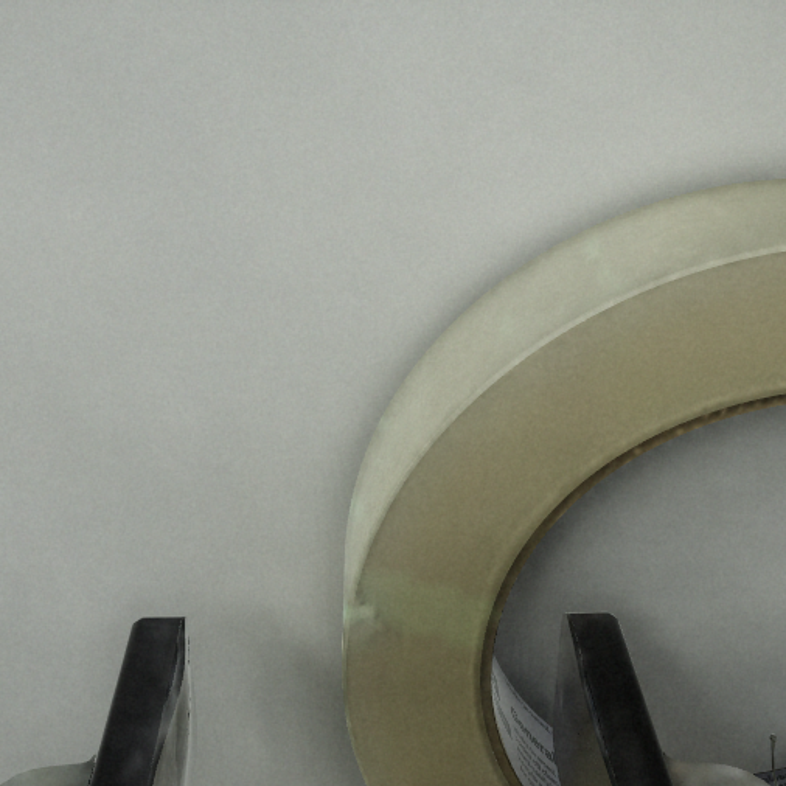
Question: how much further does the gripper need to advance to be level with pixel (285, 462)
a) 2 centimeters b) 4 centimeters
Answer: a) 2 centimeters

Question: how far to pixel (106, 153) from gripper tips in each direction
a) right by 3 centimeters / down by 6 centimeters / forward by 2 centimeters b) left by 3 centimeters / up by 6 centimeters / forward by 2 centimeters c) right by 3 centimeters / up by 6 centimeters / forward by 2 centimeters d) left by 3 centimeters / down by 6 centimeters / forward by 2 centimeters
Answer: b) left by 3 centimeters / up by 6 centimeters / forward by 2 centimeters

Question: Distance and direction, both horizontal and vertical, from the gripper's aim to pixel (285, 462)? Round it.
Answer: Left by 1 centimeter / up by 2 centimeters.

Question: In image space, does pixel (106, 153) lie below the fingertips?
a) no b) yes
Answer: a) no

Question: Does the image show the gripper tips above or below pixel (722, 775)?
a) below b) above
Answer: b) above

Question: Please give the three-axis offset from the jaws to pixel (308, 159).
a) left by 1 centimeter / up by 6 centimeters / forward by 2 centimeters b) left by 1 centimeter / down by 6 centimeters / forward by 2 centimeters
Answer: a) left by 1 centimeter / up by 6 centimeters / forward by 2 centimeters

